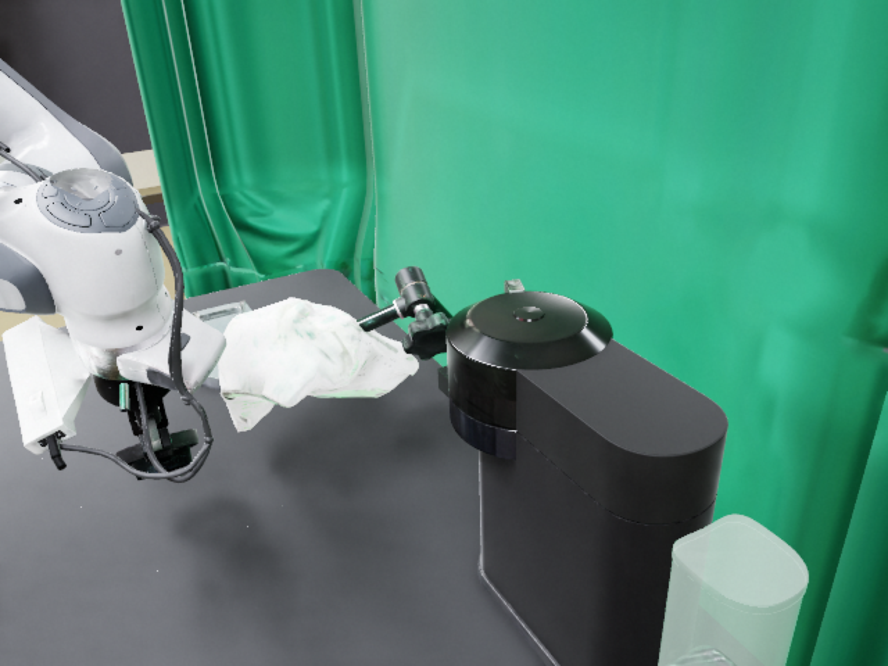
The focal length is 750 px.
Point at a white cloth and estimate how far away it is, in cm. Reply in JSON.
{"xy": [312, 346], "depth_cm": 91.0}
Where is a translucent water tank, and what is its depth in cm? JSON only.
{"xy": [723, 601], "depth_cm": 48.6}
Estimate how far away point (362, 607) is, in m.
0.781
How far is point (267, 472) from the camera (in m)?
0.985
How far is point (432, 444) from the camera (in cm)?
102.5
